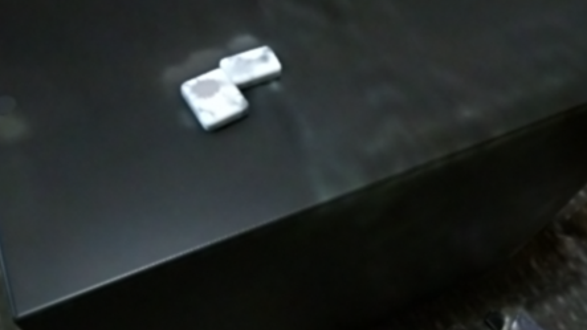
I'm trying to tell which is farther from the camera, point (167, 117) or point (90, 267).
Point (167, 117).

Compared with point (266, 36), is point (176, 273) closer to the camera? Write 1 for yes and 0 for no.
1

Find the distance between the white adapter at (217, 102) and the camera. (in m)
0.372 metres.

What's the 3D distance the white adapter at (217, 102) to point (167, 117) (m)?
0.033 metres.

